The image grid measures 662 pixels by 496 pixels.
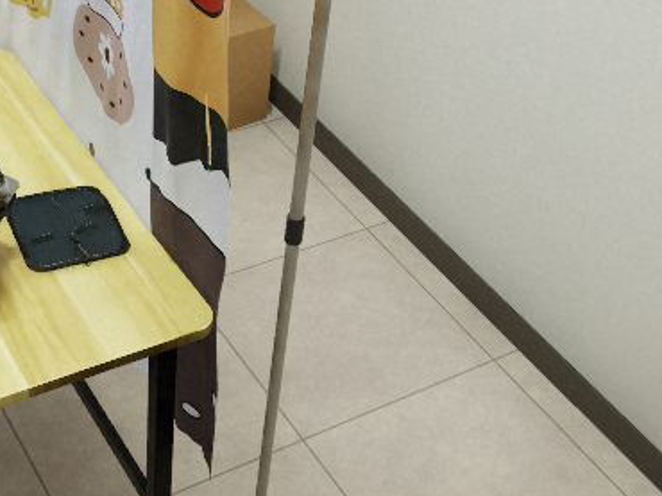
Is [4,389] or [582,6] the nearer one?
[4,389]

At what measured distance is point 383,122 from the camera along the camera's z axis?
3.343 m

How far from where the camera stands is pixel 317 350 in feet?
9.816

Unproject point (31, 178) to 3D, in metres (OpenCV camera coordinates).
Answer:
(-0.585, -0.136, 2.207)

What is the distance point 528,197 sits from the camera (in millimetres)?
2891

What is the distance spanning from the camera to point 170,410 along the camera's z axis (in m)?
2.128

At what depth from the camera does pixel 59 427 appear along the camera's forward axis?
2692 millimetres

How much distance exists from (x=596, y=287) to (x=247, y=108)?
1.403 meters

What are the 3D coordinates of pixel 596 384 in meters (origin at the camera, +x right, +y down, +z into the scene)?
(0.660, 0.339, 2.873)

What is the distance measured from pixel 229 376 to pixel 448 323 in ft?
2.094

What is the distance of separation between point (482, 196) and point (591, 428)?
2.168 feet

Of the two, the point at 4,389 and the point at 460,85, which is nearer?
the point at 4,389

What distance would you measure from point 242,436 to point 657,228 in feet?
3.518

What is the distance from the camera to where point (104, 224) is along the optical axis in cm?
211.5

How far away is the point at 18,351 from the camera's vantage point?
185.7 cm

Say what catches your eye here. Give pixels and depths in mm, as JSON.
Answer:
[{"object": "black scissor pouch", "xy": [38, 233], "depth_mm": 2076}]

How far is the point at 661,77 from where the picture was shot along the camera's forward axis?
2.424 metres

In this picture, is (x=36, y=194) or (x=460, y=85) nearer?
(x=36, y=194)
